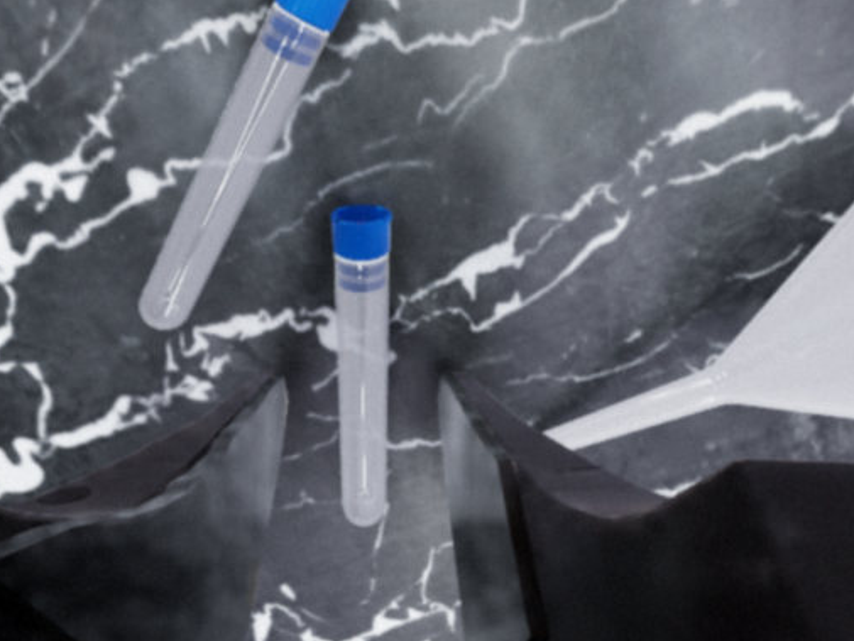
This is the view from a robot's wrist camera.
the spot at pixel 672,92 ahead of fingertips along the tool axis (cm): 3.2
fingertip-to-spot at pixel 672,92 lateral offset (cm): right 6.5
